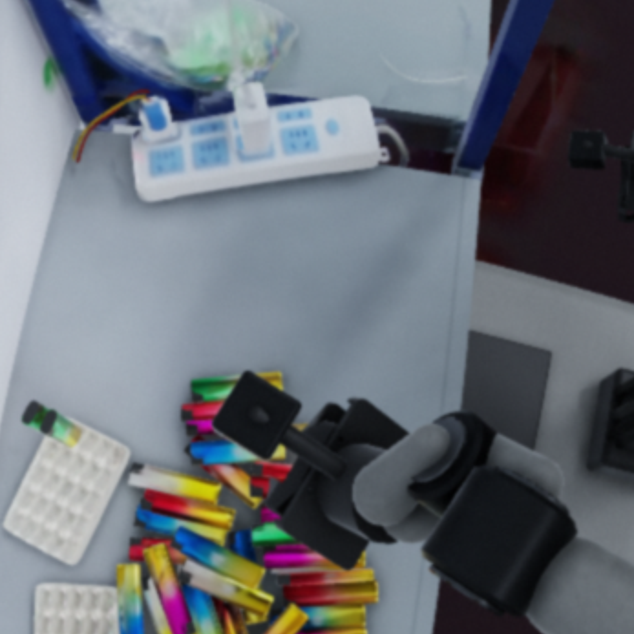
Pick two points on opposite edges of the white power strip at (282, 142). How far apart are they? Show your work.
Actual size ≈ 23.2 cm
Opposite edges: (133, 165), (376, 128)
Apparent size = √((376 - 133)² + (165 - 128)²) = 246 px
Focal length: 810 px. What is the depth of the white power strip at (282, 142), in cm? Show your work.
Distance from the camera = focal length × actual size / apparent size = 810 × 23.2 / 246 = 76.4 cm
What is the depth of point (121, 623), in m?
0.66
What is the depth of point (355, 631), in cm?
65.8
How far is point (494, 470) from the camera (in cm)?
38.7
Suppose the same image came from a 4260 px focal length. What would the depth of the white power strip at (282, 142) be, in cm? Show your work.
Distance from the camera = focal length × actual size / apparent size = 4260 × 23.2 / 246 = 401.8 cm
